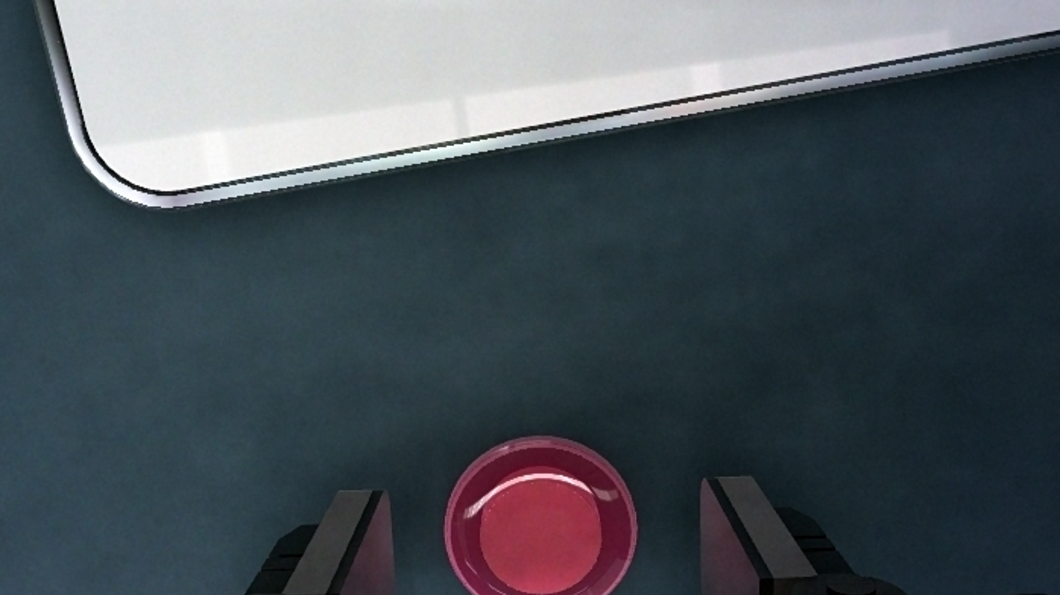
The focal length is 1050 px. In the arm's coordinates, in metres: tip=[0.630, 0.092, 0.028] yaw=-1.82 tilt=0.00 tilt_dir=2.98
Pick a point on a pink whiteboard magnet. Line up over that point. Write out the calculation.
Pink whiteboard magnet: pixel (533, 489)
Where the gripper would land: (545, 528)
Error right in the image ≈ -0.002 m
Error up in the image ≈ 0.007 m
Image right, in the arm's axes = (cos(yaw), sin(yaw)) = (cos(-1.82), sin(-1.82)) = (-0.247, -0.969)
Image up, in the arm's axes = (-sin(yaw), cos(yaw)) = (0.969, -0.247)
Move = error right × image right + error up × image up = -0.002 × (-0.247, -0.969) + 0.007 × (0.969, -0.247) = (0.007, 0.000) m
Target = tip + move = (0.630, 0.092) + (0.007, 0.000) = (0.637, 0.092) m
Length of the move = √(0.007² + 0.000²) = 0.007 m
Already lined up (within 0.02 m)? 0.007 < 0.02, so yes
